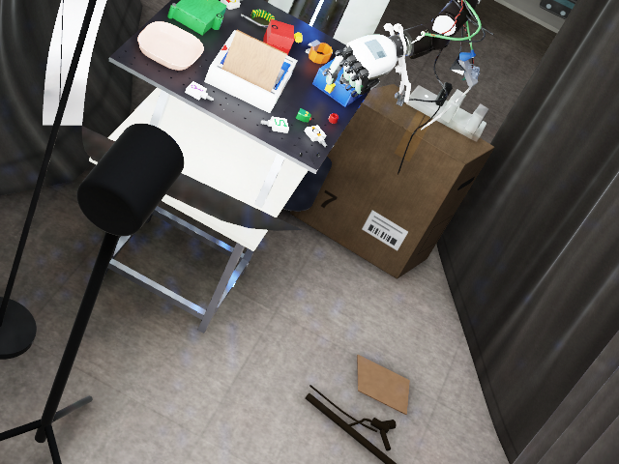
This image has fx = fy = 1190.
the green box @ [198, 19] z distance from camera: 2.7 meters.
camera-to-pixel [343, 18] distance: 3.2 meters.
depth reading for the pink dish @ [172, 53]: 2.6 meters.
